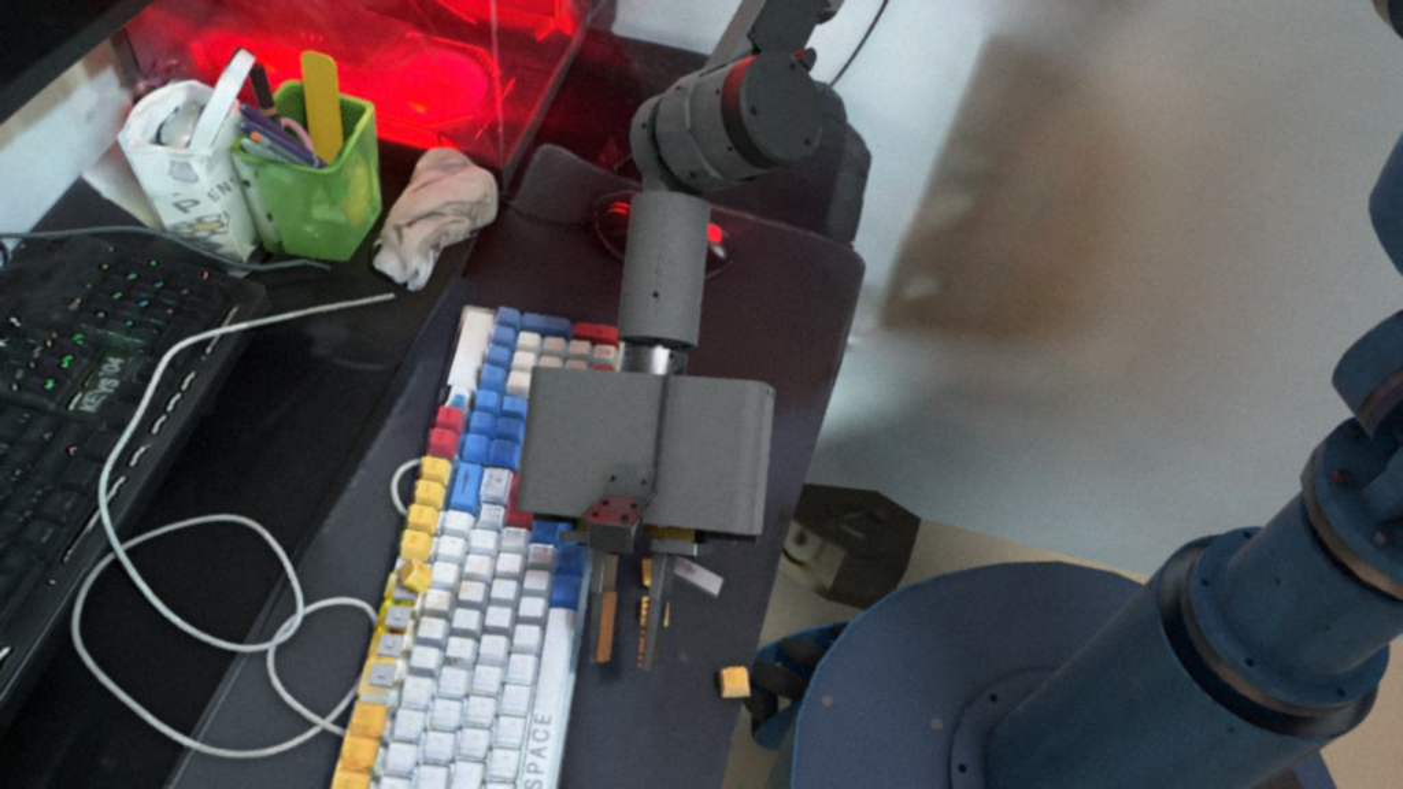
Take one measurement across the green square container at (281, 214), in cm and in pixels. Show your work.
Physical span ~ 10.0 cm
Opposite edges: (251, 210), (378, 164)
Apparent span = sqrt((378 - 251)**2 + (210 - 164)**2) = 135 px
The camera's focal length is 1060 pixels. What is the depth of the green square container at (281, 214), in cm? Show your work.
Depth = focal length * physical span / apparent span = 1060 * 10.0 / 135 = 78.5 cm
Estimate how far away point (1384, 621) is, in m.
0.65
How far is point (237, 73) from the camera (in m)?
0.72
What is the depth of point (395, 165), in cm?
89.6
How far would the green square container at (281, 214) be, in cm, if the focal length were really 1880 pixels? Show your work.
Depth = focal length * physical span / apparent span = 1880 * 10.0 / 135 = 139.3 cm
